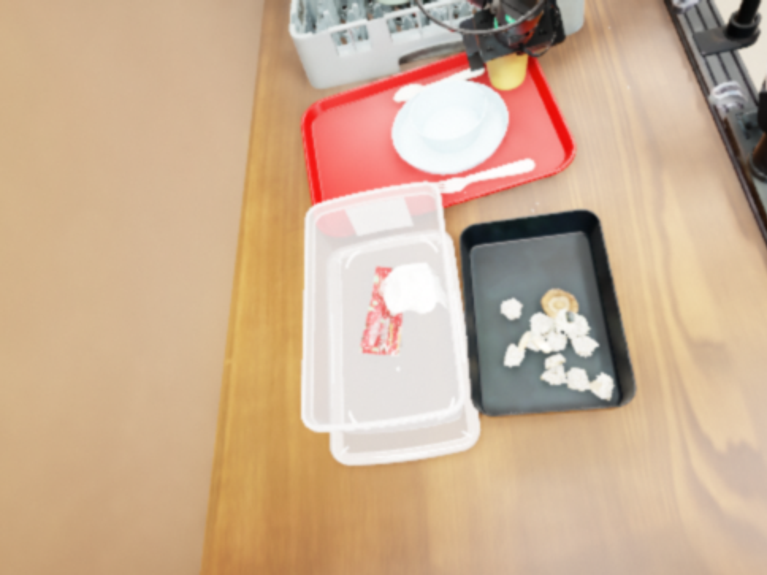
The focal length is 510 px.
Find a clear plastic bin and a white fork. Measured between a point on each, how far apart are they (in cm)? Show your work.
Clear plastic bin: at (390, 404), depth ~ 66.1 cm
White fork: at (514, 168), depth ~ 77.1 cm
Offset across the image ~ 38.3 cm
Depth offset = 77.1 - 66.1 = 11.0 cm
Total distance = sqrt(offset across the image**2 + depth offset**2) = sqrt(38.3**2 + 11.0**2) = 39.8 cm
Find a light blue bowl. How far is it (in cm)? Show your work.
Pixel: (454, 110)
Edges: (410, 117), (484, 117)
Span in pixels = 484 - 410 = 74 px
Physical span ~ 11.7 cm
Distance from the camera = focal length * physical span / span in pixels = 510 * 11.7 / 74 = 80.6 cm
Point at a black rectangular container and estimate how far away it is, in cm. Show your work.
Pixel: (560, 260)
Edges: (537, 214), (555, 413)
Span in pixels = sqrt((555 - 537)**2 + (413 - 214)**2) = 200 px
Physical span ~ 26.7 cm
Distance from the camera = focal length * physical span / span in pixels = 510 * 26.7 / 200 = 68.1 cm
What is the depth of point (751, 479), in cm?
55.4
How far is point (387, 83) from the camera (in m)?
0.896
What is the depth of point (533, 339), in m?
0.647
